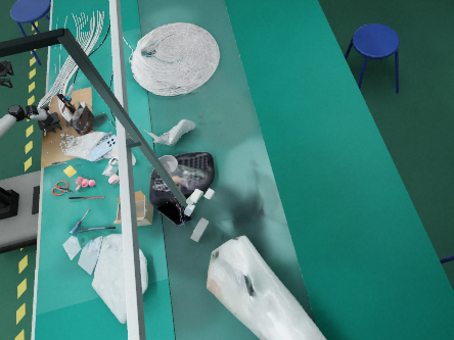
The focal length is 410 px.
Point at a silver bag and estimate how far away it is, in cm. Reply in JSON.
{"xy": [183, 128], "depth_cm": 207.7}
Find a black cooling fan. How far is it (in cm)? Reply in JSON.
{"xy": [85, 114], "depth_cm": 215.8}
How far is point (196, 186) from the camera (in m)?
1.940
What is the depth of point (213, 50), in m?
2.407
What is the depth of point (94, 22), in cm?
263.3
